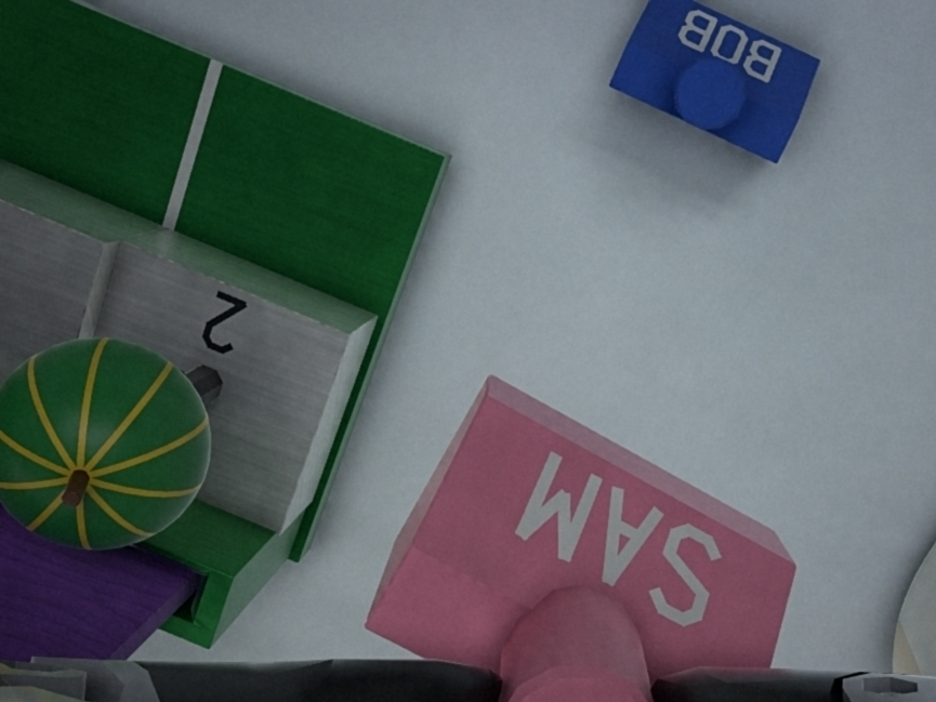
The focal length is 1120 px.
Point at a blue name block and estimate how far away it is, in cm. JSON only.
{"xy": [722, 96], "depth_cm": 22.4}
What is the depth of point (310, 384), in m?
0.256
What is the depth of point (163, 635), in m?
0.318
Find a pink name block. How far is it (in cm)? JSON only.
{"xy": [490, 567], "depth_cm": 11.2}
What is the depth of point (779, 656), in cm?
30.0
